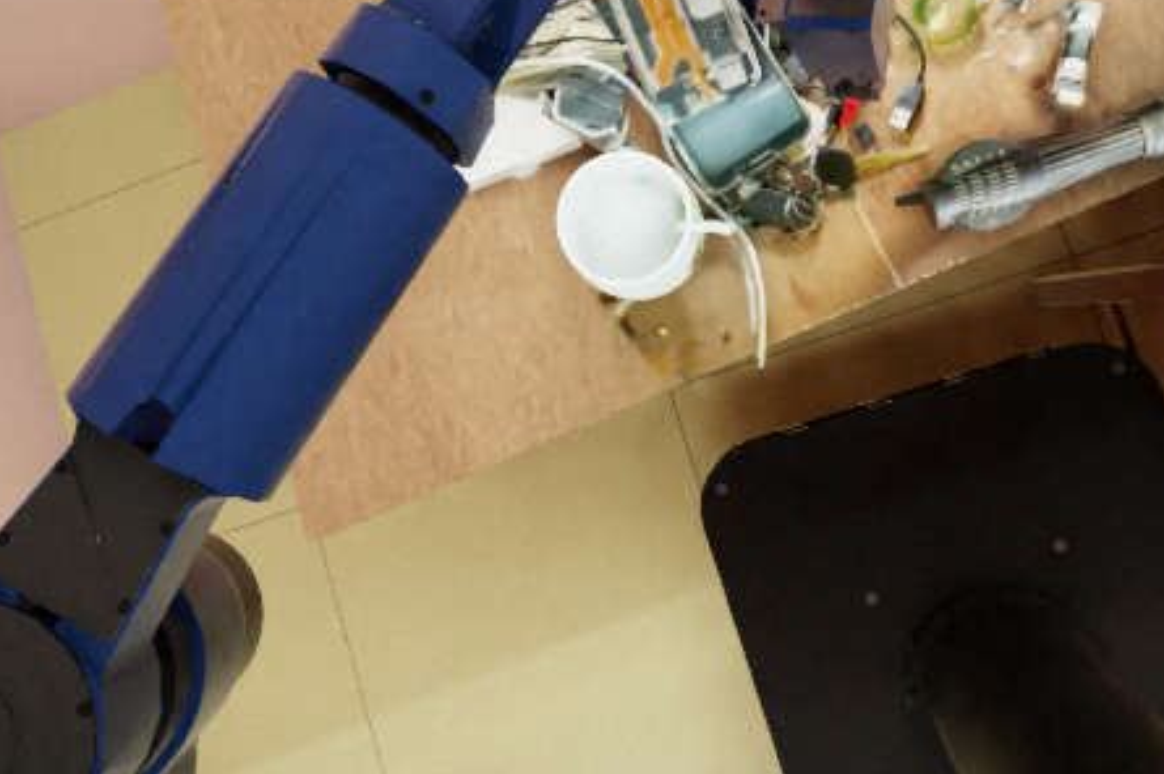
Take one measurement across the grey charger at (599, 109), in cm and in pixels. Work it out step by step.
Physical size ≈ 5.4 cm
Edges: (557, 88), (627, 123)
Apparent size = √((627 − 557)² + (123 − 88)²) = 78 px
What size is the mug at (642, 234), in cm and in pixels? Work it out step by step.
Physical size ≈ 10.3 cm
Edges: (578, 169), (687, 279)
Apparent size = √((687 − 578)² + (279 − 169)²) = 155 px
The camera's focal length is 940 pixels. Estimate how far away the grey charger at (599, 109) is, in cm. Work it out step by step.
Depth = focal length × physical size ÷ apparent size = 940 × 5.4 ÷ 78 = 65.1 cm
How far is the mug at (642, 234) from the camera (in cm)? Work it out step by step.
Depth = focal length × physical size ÷ apparent size = 940 × 10.3 ÷ 155 = 62.5 cm
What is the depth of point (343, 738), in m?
1.453
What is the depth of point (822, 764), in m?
0.975
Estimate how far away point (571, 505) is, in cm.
141.8
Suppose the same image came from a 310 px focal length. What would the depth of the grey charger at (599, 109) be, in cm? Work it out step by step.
Depth = focal length × physical size ÷ apparent size = 310 × 5.4 ÷ 78 = 21.5 cm
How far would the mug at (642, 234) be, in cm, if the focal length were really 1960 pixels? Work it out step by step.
Depth = focal length × physical size ÷ apparent size = 1960 × 10.3 ÷ 155 = 130.2 cm
